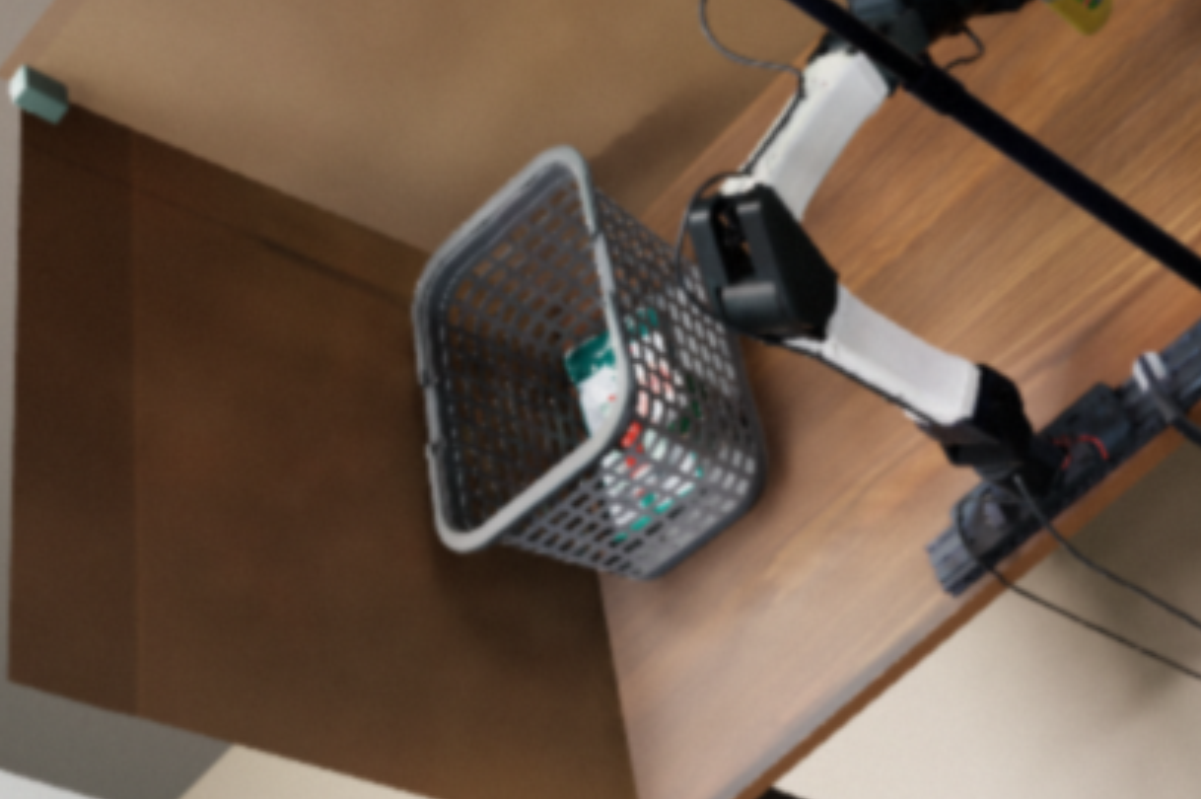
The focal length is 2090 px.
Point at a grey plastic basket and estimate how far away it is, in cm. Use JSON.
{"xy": [746, 472], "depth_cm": 222.9}
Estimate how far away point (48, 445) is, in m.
2.020
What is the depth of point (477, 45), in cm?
243.2
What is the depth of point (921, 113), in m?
2.331
